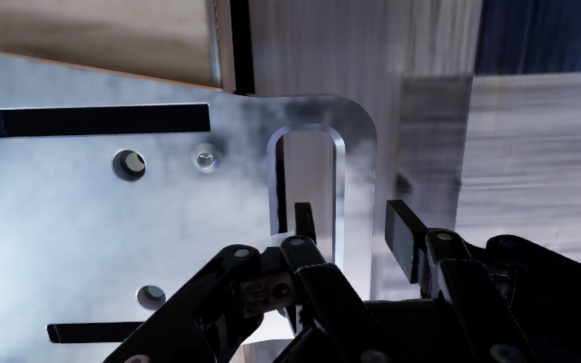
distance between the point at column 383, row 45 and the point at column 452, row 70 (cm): 18
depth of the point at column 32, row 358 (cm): 19
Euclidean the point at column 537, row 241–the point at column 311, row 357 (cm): 118
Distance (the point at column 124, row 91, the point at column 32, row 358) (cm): 16
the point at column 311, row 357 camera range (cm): 8
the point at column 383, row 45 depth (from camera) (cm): 85
